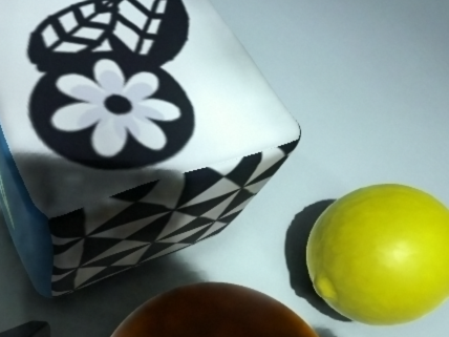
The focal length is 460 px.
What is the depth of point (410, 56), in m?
0.32
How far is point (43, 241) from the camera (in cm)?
11.6
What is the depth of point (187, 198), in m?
0.13
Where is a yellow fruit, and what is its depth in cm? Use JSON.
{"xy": [386, 268], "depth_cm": 15.7}
